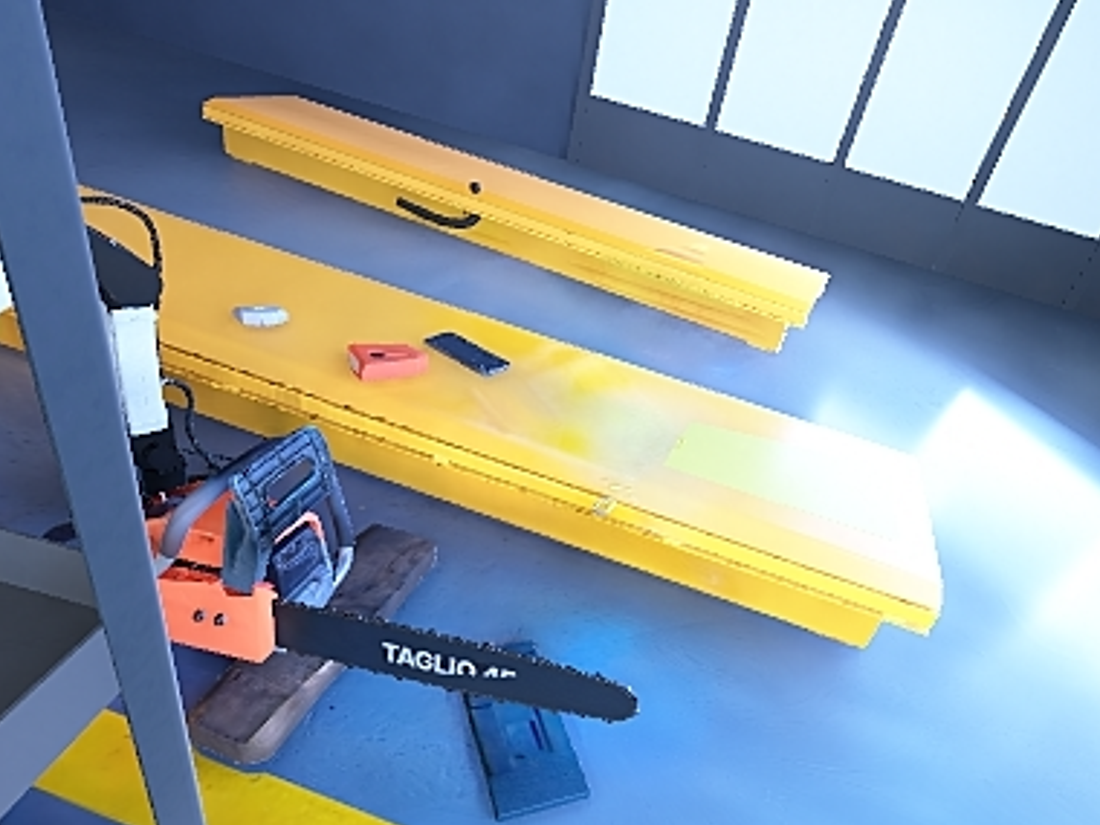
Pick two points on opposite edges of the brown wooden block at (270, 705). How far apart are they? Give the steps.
Physical span ≈ 11.5 cm
Opposite edges: (226, 669), (295, 726)
Apparent span = sqrt((295 - 226)^2 + (726 - 669)^2) = 89 px
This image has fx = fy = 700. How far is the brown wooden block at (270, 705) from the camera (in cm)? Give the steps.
Distance = focal length * physical span / apparent span = 700 * 11.5 / 89 = 90.4 cm
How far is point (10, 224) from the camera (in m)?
0.263
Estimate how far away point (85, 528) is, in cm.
34.2
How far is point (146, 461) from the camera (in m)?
1.055
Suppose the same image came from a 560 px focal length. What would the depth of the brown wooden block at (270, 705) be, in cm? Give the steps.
Distance = focal length * physical span / apparent span = 560 * 11.5 / 89 = 72.4 cm
